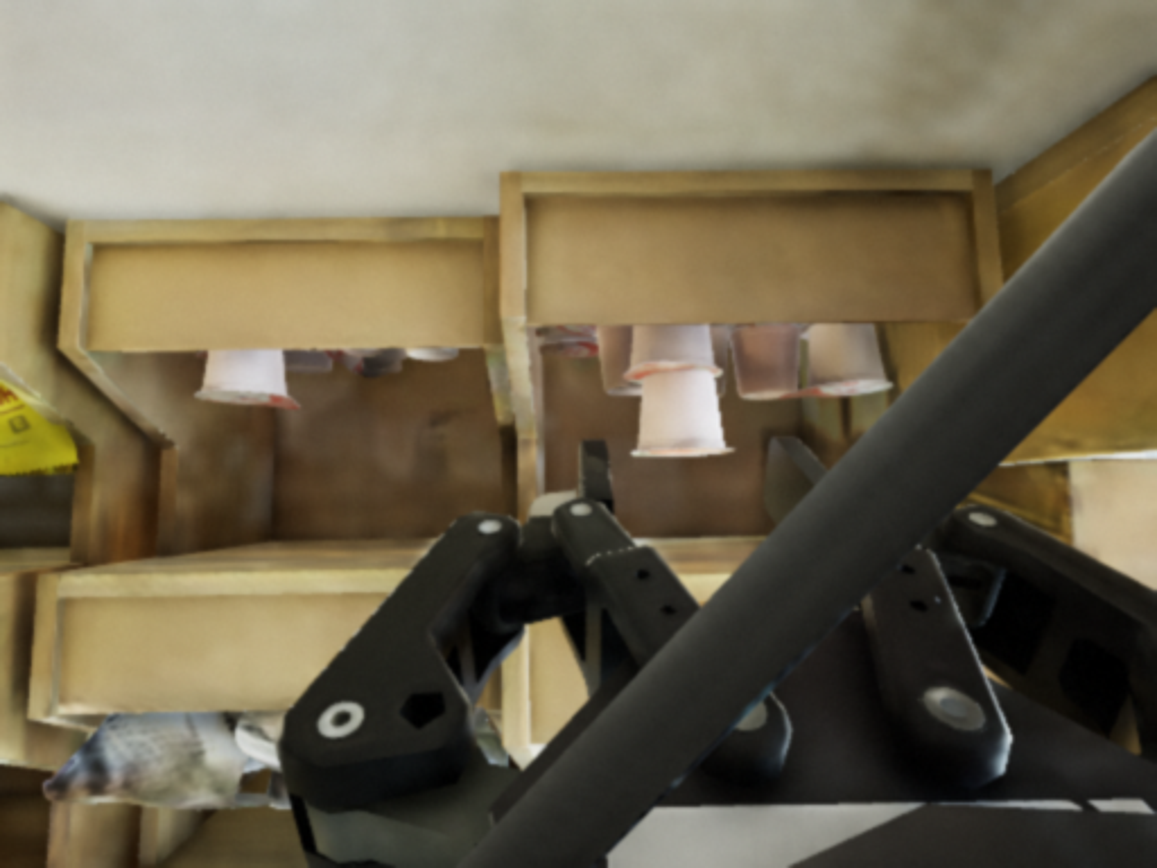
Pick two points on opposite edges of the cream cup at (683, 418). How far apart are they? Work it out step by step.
Real span ≈ 2.9 cm
Edge pixels: (683, 369), (683, 456)
Apparent span = 456 - 369 = 87 px
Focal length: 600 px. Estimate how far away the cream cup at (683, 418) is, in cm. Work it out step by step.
Depth = focal length * real span / apparent span = 600 * 2.9 / 87 = 20.0 cm
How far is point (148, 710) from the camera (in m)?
0.207
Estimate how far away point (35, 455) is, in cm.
23.8
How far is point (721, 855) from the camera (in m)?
0.061
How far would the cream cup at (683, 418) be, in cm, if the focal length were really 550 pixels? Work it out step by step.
Depth = focal length * real span / apparent span = 550 * 2.9 / 87 = 18.3 cm
